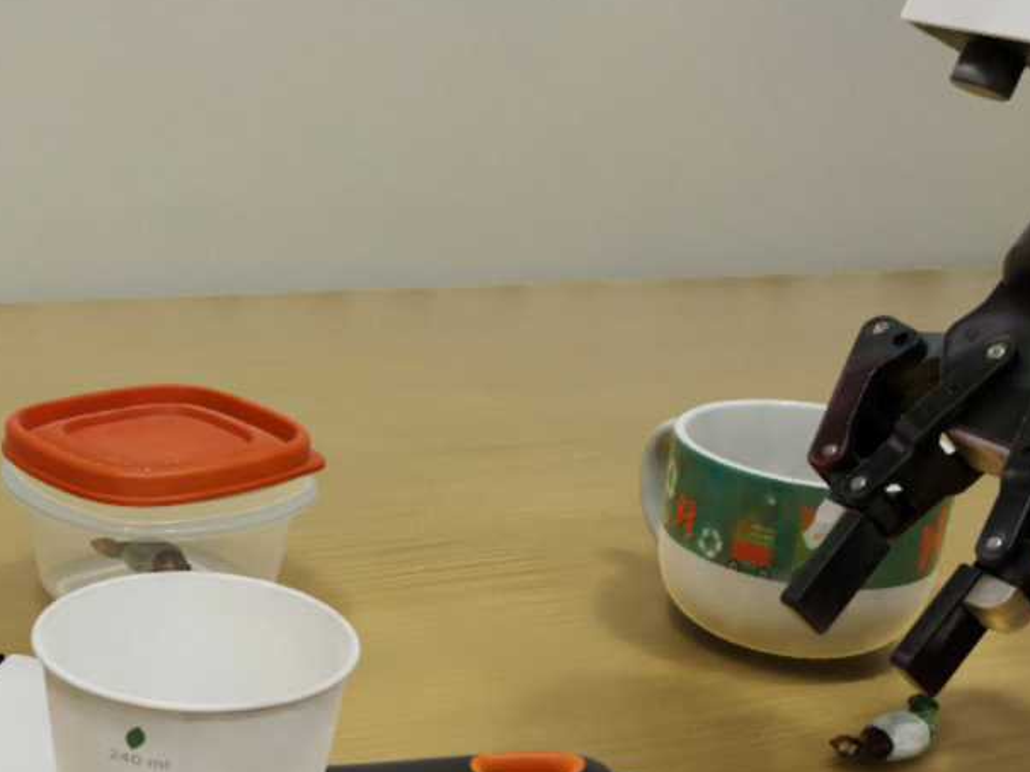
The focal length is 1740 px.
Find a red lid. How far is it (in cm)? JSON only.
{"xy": [179, 438], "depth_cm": 72.2}
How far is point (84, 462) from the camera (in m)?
0.667
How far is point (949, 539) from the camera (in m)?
0.902
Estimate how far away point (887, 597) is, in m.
0.715
